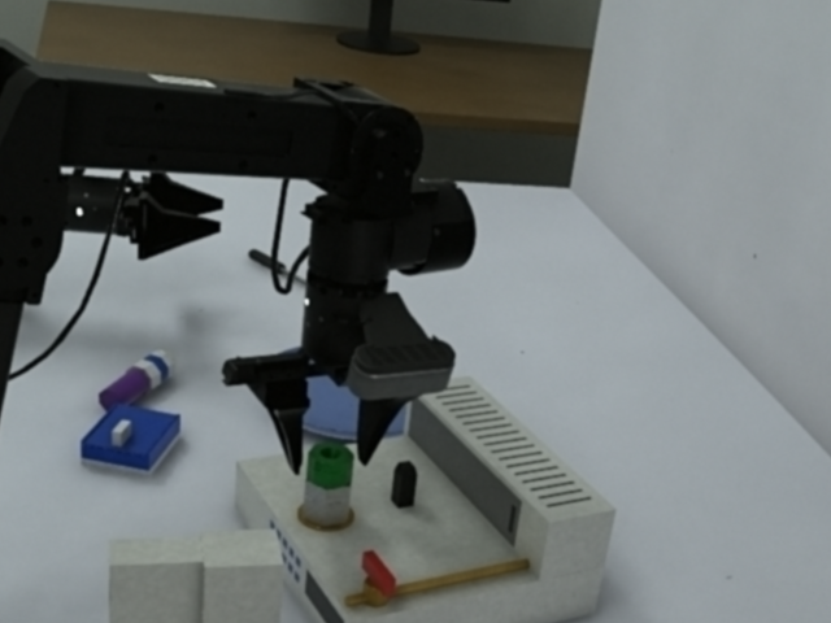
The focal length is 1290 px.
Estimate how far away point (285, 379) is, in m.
0.892
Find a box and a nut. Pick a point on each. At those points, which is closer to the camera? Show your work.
Box: pixel (133, 435), depth ~ 111.5 cm
Nut: pixel (325, 462), depth ~ 96.1 cm
Compare the depths: 96.1 < 111.5
Closer to the camera: nut
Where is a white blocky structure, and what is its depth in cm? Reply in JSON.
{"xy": [249, 566], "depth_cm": 79.0}
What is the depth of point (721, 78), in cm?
153.1
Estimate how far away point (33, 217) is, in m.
0.694
